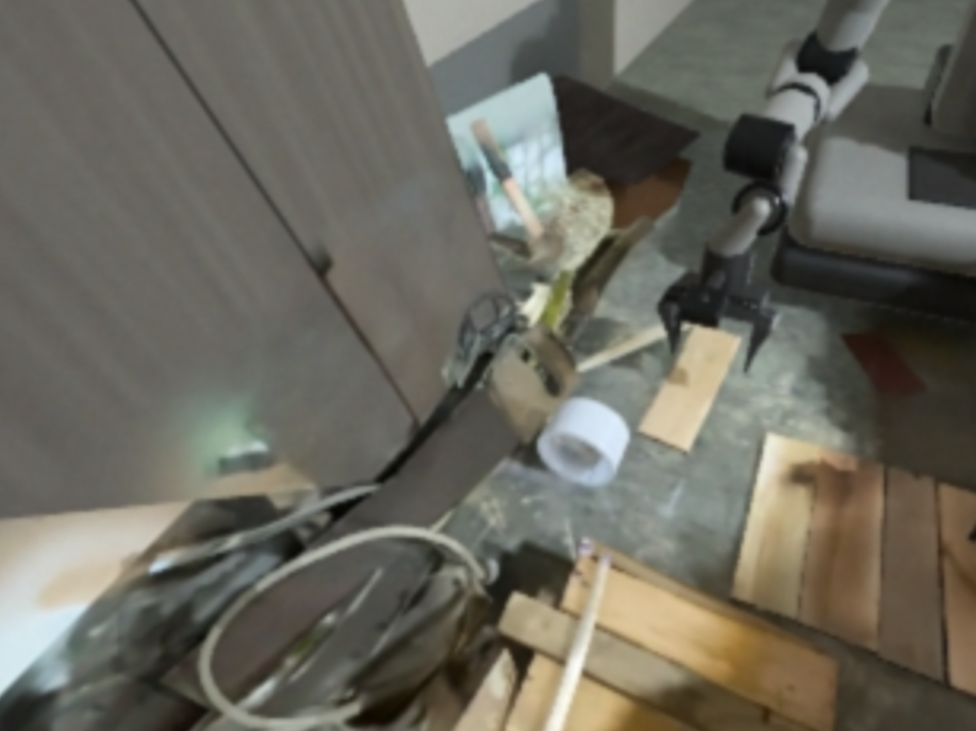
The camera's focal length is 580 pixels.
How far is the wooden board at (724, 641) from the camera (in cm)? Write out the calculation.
Real span ≈ 5.4 cm
Edge pixels: (707, 679), (735, 620)
Apparent span = √((735 − 707)² + (679 − 620)²) = 65 px
Depth = focal length × real span ÷ apparent span = 580 × 5.4 ÷ 65 = 48.2 cm
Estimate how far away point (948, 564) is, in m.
0.585
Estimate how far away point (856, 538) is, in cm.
60.9
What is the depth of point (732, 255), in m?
0.644
